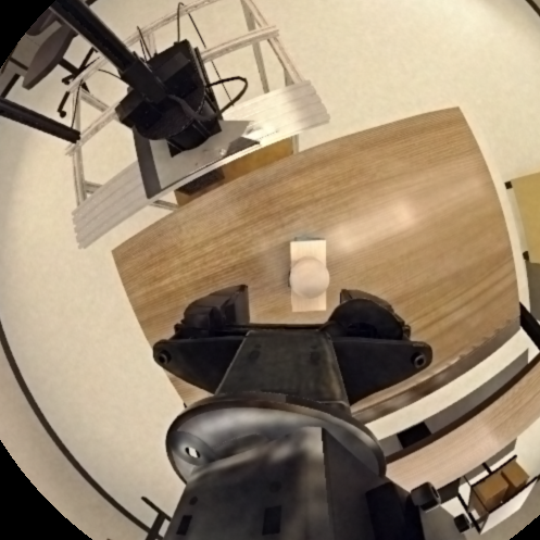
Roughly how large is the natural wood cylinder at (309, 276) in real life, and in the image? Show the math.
Physical span ≈ 3.0 cm
Opposite edges: (309, 256), (309, 298)
Span in pixels = 298 − 256 = 42 px
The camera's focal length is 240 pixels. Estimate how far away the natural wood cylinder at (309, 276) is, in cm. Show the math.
Depth = focal length × physical span / span in pixels = 240 × 3.0 / 42 = 17.1 cm
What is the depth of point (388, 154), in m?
0.31
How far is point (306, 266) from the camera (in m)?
0.17
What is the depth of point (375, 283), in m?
0.32
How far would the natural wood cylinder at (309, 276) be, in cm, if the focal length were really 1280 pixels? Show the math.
Depth = focal length × physical span / span in pixels = 1280 × 3.0 / 42 = 91.4 cm
